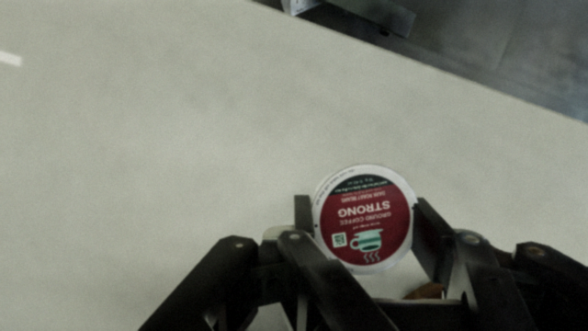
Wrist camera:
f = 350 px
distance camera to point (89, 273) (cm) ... 24.2
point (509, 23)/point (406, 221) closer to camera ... point (406, 221)
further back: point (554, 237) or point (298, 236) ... point (554, 237)
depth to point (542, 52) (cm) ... 113.6
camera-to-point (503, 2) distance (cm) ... 108.8
